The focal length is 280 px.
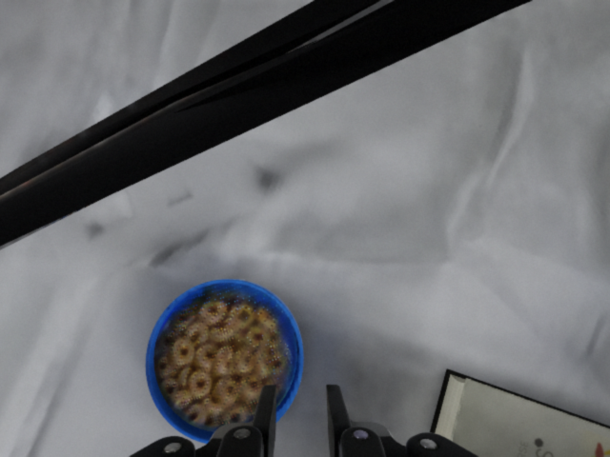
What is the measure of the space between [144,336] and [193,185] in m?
0.124

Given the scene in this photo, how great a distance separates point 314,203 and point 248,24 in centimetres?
17.1

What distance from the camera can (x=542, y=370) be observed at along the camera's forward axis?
0.213m

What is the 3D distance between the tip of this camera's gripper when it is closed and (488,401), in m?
0.137

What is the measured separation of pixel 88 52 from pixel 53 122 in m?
0.068

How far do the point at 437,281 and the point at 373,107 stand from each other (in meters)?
0.152

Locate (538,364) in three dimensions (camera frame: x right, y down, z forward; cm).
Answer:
(17.6, 10.3, 21.3)

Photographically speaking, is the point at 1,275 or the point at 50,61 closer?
the point at 1,275

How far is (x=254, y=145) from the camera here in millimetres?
235

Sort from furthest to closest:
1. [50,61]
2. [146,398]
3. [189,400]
[50,61] > [146,398] > [189,400]

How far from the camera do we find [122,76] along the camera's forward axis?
24.3 cm

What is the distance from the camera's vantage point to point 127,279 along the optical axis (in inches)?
8.74

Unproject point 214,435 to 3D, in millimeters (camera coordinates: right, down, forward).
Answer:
(-29, 68, 92)

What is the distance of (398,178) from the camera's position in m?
0.232

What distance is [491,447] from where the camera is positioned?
0.181 metres

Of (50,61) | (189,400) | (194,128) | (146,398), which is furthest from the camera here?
(50,61)

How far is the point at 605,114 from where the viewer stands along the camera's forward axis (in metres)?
0.227

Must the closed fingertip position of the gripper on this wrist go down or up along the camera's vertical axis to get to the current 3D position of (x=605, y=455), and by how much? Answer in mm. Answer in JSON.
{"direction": "down", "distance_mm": 64}

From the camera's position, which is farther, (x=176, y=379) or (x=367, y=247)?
(x=367, y=247)

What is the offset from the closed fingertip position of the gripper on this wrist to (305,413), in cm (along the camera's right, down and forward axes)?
(0.1, 5.6, 8.3)

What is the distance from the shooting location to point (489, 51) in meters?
0.241

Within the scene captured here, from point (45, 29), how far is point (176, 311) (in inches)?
11.04

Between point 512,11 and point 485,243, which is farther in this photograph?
point 512,11

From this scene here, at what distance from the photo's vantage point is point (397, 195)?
23.0 cm

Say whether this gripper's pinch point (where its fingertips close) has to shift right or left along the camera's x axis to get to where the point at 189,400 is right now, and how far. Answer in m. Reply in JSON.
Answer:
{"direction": "left", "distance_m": 0.073}

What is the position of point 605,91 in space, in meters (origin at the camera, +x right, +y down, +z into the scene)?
(0.241, -0.109, 0.227)

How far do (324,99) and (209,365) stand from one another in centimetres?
22.1
